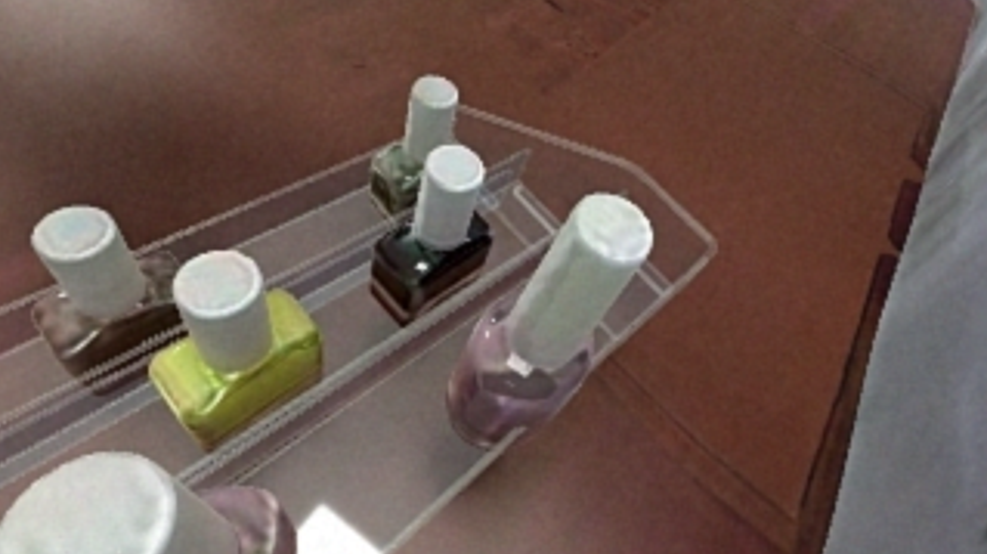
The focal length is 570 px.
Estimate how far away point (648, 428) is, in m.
0.234
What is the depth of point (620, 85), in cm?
36.3
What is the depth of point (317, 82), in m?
0.289
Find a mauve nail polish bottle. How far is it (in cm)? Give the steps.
Pixel: (530, 394)
Edges: (465, 346), (562, 408)
Apparent span = √((562 - 465)² + (408 - 346)²) = 115 px
Physical span ≈ 2.6 cm
Distance from the camera = focal length · physical span / apparent span = 570 · 2.6 / 115 = 12.9 cm
